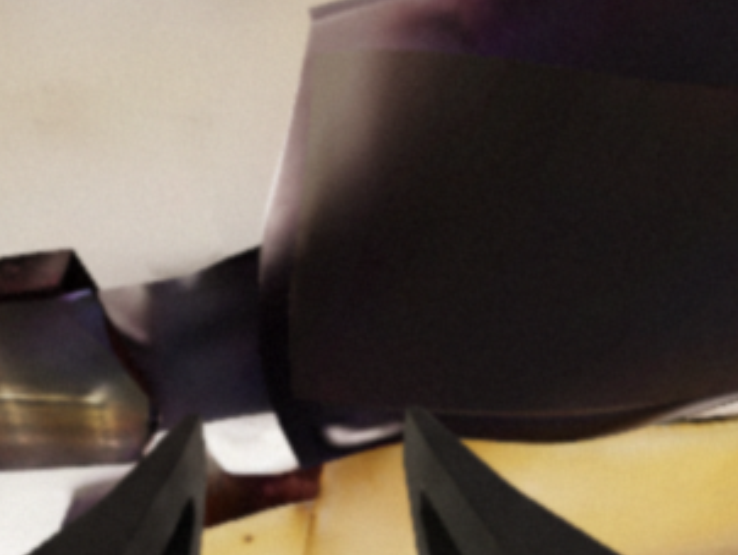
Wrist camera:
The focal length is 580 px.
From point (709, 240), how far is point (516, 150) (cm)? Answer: 6.7 centimetres.
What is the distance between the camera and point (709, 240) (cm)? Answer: 18.4 centimetres.
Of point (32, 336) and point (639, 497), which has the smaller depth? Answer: Point (32, 336).
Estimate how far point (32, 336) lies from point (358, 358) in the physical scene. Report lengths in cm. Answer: 11.4 centimetres.
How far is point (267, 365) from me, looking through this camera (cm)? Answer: 18.8 centimetres.
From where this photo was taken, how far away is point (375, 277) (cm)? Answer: 16.8 centimetres.
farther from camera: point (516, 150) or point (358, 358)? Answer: Point (358, 358).
